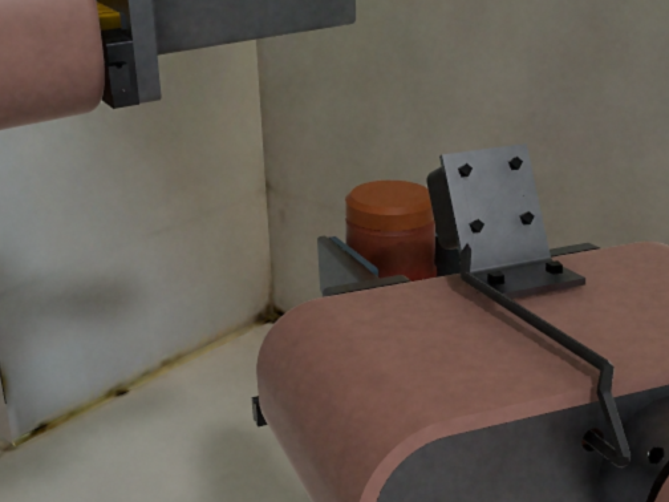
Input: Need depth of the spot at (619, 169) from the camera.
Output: About 0.575 meters.
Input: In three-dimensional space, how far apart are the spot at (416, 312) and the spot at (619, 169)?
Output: Around 0.369 meters, point to point.
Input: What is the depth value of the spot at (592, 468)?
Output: The camera is 0.204 meters from the spot at (592, 468).
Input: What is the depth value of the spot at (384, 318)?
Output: Looks like 0.243 meters.
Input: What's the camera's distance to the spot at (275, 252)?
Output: The camera is 0.825 meters from the spot at (275, 252).
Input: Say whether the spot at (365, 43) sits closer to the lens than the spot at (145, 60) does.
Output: no
